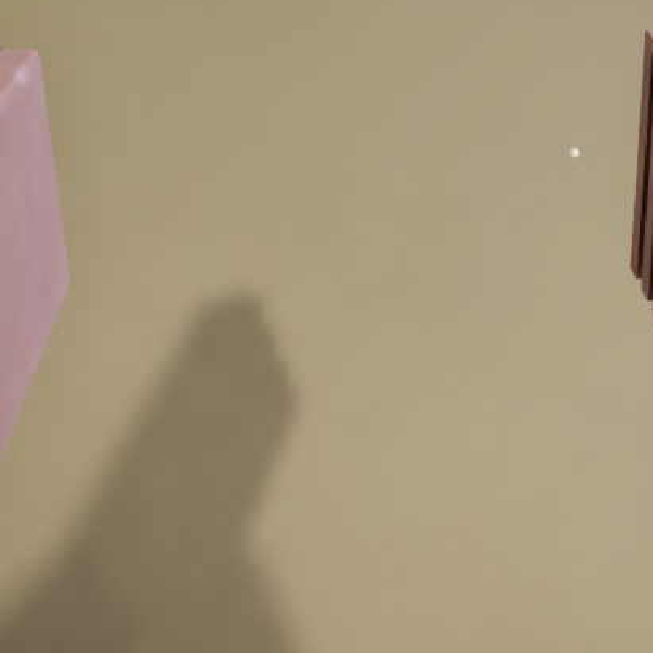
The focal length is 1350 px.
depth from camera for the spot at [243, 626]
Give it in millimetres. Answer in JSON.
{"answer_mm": 179}
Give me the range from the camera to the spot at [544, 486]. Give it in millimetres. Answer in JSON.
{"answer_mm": 189}
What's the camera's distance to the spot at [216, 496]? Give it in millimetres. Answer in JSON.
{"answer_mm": 183}
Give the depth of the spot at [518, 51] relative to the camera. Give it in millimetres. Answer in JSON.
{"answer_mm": 204}
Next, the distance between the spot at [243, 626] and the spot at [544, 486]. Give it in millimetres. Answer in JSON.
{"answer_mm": 46}
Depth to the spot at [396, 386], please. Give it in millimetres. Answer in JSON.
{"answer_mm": 189}
